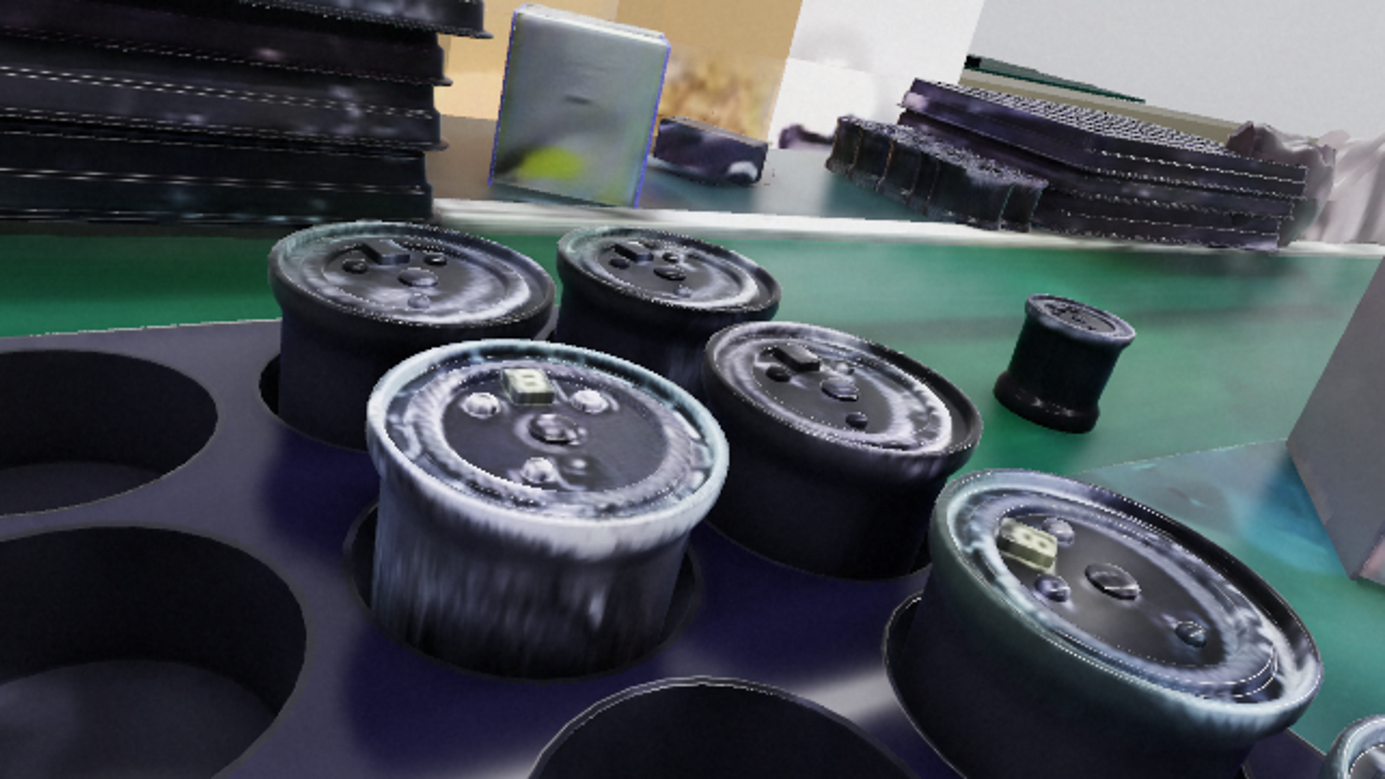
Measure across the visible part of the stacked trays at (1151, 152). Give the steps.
True span: about 61.4 cm
Edges: (902, 102), (1306, 183)
Apparent span = sqrt((1306 - 902)^2 + (183 - 102)^2) = 412 px
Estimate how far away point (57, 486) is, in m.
0.24
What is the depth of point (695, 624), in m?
0.19
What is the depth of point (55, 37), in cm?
53.0
